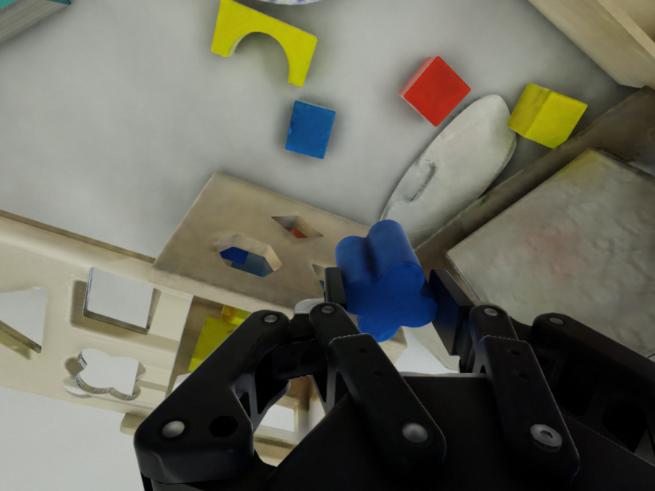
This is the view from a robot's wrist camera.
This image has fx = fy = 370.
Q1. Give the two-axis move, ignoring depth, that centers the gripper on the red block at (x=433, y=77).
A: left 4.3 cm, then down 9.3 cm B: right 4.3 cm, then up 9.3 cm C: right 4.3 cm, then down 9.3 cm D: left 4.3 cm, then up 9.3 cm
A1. B

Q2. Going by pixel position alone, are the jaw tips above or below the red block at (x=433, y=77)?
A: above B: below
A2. B

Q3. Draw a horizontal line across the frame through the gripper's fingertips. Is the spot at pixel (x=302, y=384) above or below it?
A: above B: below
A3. B

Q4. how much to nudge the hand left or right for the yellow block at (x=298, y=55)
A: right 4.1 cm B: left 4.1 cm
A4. B

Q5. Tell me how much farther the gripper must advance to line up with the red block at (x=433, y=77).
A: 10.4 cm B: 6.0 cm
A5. A

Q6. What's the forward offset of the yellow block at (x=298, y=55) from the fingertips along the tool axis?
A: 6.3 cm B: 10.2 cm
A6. B

